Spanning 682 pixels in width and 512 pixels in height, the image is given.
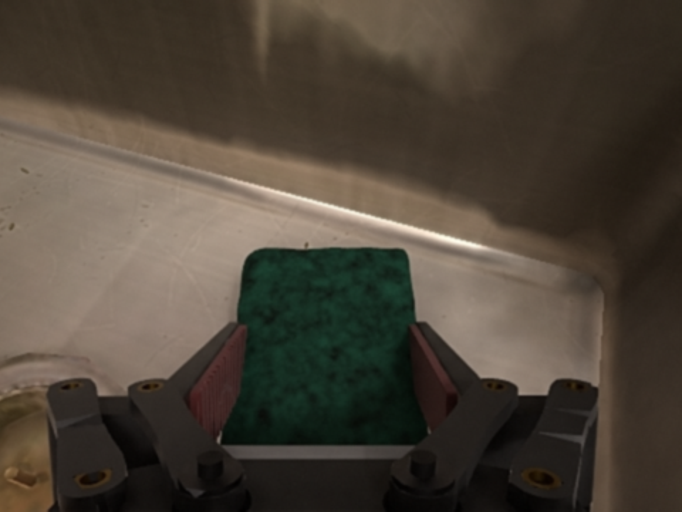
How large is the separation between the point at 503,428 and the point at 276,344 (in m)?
0.101

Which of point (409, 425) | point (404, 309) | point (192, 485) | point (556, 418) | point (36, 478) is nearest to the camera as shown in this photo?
point (192, 485)

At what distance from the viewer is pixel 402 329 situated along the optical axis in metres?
0.198

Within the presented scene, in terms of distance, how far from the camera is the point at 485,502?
0.082 meters

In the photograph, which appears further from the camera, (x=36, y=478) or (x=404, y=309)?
(x=36, y=478)

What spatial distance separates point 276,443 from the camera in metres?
0.172

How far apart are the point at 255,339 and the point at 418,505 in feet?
0.420

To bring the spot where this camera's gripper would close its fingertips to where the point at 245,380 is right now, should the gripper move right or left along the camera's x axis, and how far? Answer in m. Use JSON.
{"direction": "left", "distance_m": 0.031}

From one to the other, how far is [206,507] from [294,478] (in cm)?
1.8

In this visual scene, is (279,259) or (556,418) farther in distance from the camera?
(279,259)

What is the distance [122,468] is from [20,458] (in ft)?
0.685

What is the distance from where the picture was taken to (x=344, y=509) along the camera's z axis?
0.080m

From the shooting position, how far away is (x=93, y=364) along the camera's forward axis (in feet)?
0.818

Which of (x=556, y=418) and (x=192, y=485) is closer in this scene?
(x=192, y=485)

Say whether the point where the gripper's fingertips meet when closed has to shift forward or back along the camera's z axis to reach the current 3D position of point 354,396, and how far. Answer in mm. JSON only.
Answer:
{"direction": "back", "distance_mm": 23}

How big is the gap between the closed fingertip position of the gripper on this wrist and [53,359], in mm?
150

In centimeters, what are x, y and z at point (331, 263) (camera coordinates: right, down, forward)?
(-0.4, 0.4, 21.7)

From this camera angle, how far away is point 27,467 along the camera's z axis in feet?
0.782

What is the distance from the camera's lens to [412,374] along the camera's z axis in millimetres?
187

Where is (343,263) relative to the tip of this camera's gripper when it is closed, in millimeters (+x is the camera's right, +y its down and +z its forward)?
(6, -34, 13)

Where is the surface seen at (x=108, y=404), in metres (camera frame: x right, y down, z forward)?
(-0.057, 0.037, 0.119)

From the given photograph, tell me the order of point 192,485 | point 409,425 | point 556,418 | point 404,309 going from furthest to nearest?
point 404,309 > point 409,425 > point 556,418 > point 192,485

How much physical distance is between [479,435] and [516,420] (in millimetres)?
25

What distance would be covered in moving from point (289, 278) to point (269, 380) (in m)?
0.047

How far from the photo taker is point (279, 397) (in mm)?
181

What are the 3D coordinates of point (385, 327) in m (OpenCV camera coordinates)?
(0.018, 0.029, 0.198)

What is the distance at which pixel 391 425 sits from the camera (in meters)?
0.175
